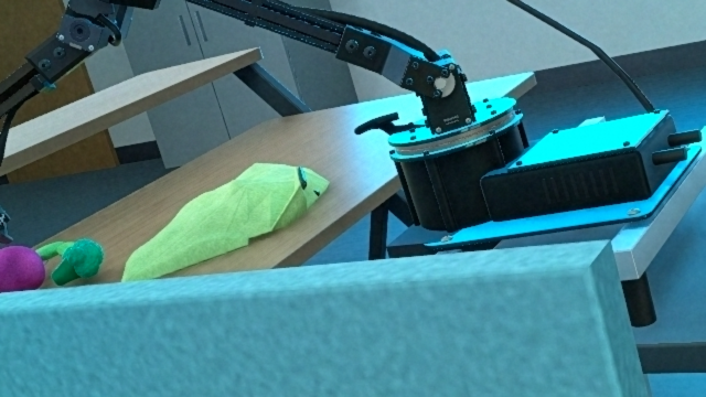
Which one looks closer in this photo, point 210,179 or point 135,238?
point 135,238

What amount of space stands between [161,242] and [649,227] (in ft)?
1.608

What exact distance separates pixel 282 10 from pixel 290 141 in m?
0.618

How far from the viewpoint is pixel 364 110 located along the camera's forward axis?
148.7 cm

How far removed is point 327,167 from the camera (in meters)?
1.221

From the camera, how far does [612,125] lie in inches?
31.65

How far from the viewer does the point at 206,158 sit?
1486 millimetres

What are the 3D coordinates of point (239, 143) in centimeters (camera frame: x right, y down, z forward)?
(-15.4, -7.4, 151.8)

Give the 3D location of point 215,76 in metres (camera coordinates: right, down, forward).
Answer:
(-0.190, -0.169, 1.542)

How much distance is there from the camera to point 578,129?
0.826 m

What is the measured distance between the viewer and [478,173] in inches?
31.47

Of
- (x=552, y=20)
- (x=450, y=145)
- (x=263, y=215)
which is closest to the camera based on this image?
(x=450, y=145)

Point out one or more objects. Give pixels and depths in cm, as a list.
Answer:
- green broccoli toy (77,264): 102.4 cm
- yellow green cloth (280,190): 108.0 cm

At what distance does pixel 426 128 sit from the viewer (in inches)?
32.92

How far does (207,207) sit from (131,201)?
1.013ft

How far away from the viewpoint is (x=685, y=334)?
673 millimetres

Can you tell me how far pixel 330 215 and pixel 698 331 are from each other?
16.62 inches

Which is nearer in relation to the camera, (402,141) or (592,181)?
(592,181)
